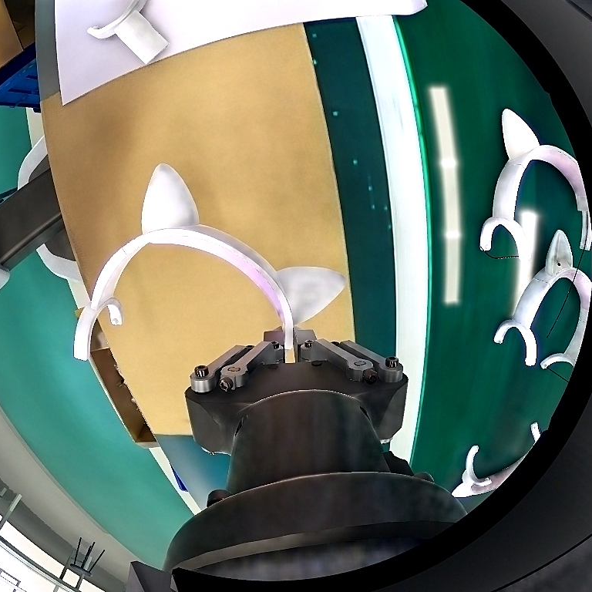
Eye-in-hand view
Getting the TCP in line with the headband located at <560, 256> takes 322 mm to the right and 66 mm up.
The camera sees the headband located at <560, 256> at a depth of 250 mm.
